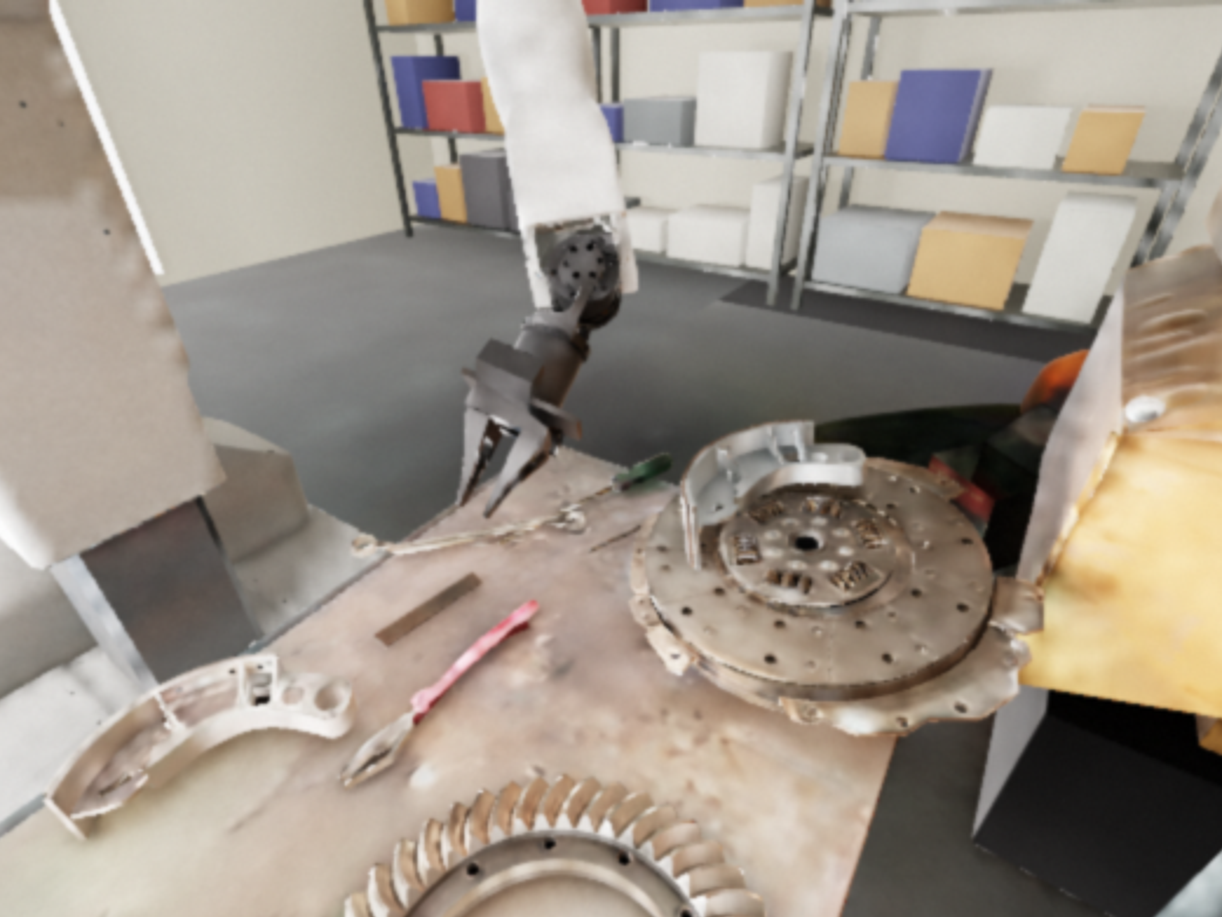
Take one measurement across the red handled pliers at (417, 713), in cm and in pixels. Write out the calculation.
Real size ≈ 22.0 cm
Edge pixels: (345, 785), (533, 600)
Apparent size = √((533 - 345)² + (785 - 600)²) = 264 px
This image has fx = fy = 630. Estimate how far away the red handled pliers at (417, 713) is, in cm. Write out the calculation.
Distance from the camera = focal length · real size / apparent size = 630 · 22.0 / 264 = 52.5 cm
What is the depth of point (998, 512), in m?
1.093
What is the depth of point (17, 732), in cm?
64.5
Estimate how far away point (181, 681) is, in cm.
50.3
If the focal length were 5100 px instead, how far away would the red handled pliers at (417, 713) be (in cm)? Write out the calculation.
Distance from the camera = focal length · real size / apparent size = 5100 · 22.0 / 264 = 425.0 cm
